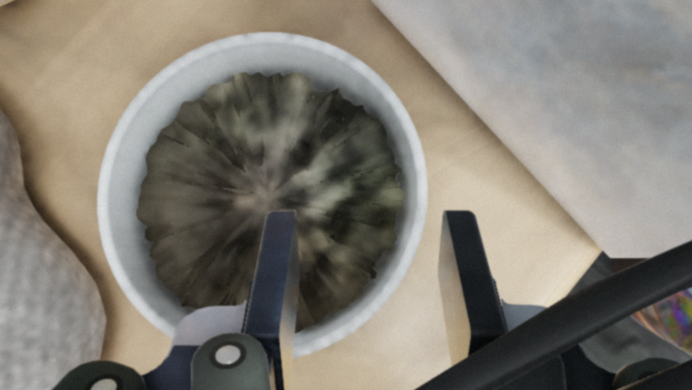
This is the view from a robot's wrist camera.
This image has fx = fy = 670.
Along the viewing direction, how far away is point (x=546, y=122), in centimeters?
About 18.2 cm
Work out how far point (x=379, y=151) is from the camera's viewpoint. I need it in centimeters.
About 18.5 cm
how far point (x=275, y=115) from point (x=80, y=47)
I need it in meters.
About 0.090 m
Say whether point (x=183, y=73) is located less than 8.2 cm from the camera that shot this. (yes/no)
No
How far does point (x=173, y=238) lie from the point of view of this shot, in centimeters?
About 18.2 cm
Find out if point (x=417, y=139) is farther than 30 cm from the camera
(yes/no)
No
